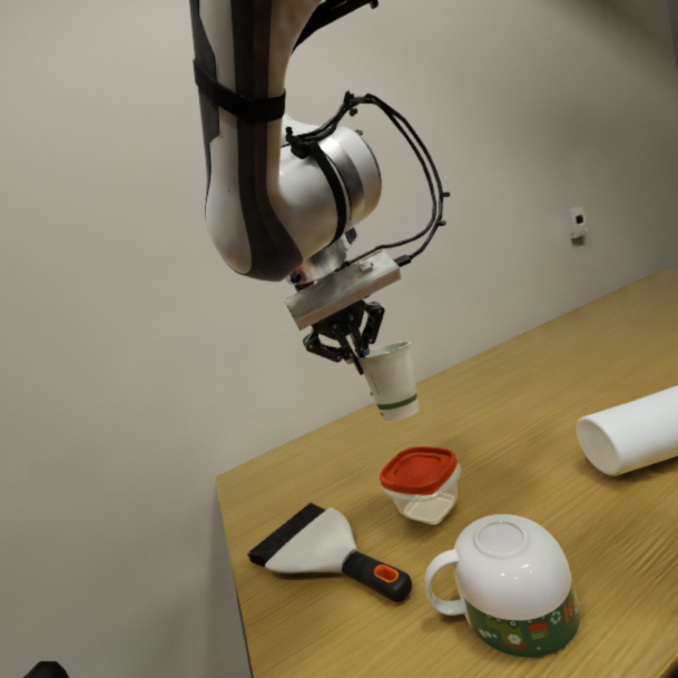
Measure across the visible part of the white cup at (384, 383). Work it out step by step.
Physical size ≈ 7.1 cm
Edges: (368, 387), (413, 378)
Apparent size = √((413 - 368)² + (387 - 378)²) = 46 px
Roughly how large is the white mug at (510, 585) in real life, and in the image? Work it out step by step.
Physical size ≈ 13.1 cm
Edges: (478, 636), (547, 531)
Apparent size = √((547 - 478)² + (636 - 531)²) = 126 px
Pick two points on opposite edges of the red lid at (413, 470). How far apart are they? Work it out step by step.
Physical size ≈ 11.7 cm
Edges: (382, 470), (453, 470)
Apparent size = 453 - 382 = 71 px
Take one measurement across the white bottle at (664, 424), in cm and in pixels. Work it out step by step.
Physical size ≈ 9.1 cm
Edges: (654, 394), (675, 456)
Apparent size = √((675 - 654)² + (456 - 394)²) = 65 px
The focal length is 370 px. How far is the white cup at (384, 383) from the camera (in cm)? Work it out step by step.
Distance = focal length · physical size / apparent size = 370 · 7.1 / 46 = 57.1 cm
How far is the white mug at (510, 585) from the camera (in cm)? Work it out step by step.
Distance = focal length · physical size / apparent size = 370 · 13.1 / 126 = 38.5 cm
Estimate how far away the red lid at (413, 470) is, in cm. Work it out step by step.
Distance = focal length · physical size / apparent size = 370 · 11.7 / 71 = 61.0 cm
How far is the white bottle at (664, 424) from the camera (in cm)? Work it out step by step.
Distance = focal length · physical size / apparent size = 370 · 9.1 / 65 = 51.8 cm
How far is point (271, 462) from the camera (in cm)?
100.6
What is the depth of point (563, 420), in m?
0.753
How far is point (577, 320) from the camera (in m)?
1.406
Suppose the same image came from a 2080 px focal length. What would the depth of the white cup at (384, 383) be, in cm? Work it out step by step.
Distance = focal length · physical size / apparent size = 2080 · 7.1 / 46 = 321.0 cm
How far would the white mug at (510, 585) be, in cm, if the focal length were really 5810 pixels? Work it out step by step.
Distance = focal length · physical size / apparent size = 5810 · 13.1 / 126 = 604.1 cm
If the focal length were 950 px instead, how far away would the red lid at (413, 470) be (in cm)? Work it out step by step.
Distance = focal length · physical size / apparent size = 950 · 11.7 / 71 = 156.5 cm
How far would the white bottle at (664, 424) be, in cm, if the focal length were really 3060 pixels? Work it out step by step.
Distance = focal length · physical size / apparent size = 3060 · 9.1 / 65 = 428.4 cm
